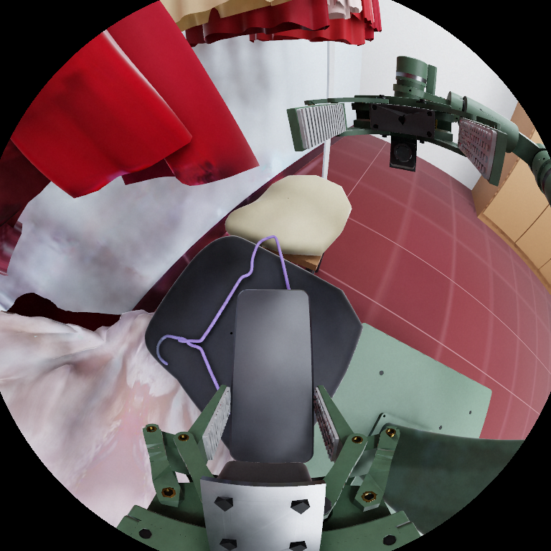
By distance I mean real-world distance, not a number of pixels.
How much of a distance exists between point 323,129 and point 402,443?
455 mm

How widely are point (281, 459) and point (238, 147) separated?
0.307m

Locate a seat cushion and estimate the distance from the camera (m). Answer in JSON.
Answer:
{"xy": [308, 214], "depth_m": 0.466}

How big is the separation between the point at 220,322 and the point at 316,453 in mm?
353

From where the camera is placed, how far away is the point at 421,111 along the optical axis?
0.293 ft

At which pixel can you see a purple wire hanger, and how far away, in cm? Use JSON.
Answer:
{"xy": [165, 336], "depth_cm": 31.6}

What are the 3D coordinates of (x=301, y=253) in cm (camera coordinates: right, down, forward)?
(6.1, -5.1, 47.5)

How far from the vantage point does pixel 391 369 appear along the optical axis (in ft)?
1.331

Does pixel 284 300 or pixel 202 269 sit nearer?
pixel 284 300

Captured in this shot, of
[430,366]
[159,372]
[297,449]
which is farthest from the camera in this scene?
[430,366]

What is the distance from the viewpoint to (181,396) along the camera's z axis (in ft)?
1.154

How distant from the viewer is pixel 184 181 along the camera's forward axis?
0.180 m

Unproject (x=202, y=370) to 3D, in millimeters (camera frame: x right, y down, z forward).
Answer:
(-117, 153, 294)

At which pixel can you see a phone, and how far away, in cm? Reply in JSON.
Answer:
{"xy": [270, 349], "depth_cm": 16.9}

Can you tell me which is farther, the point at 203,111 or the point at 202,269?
the point at 202,269

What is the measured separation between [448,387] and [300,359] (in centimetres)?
54.1

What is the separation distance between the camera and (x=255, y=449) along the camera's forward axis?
0.411 feet

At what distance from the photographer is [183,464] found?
69 millimetres

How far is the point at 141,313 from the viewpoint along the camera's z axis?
1.268ft

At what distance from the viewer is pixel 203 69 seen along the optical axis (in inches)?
4.14
